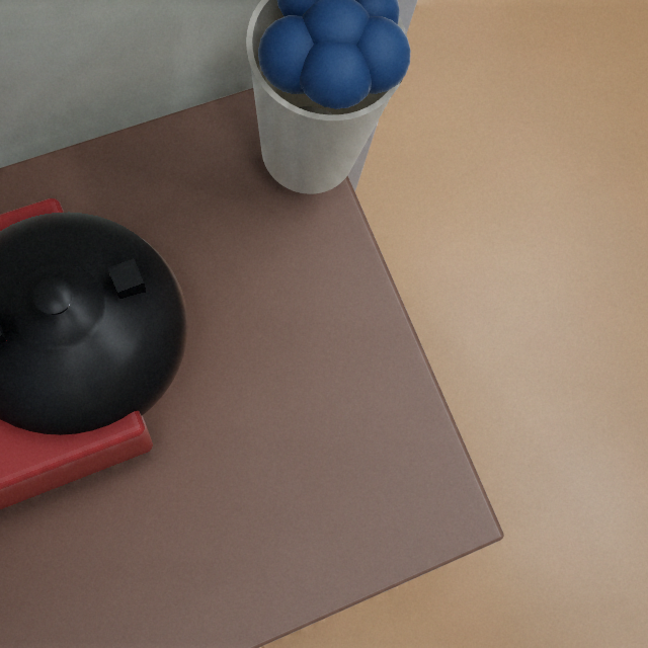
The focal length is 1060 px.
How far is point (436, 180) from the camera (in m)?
1.218
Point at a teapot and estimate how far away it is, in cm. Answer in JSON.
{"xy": [113, 320], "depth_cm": 46.0}
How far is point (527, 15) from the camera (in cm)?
128.9
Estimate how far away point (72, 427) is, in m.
0.461
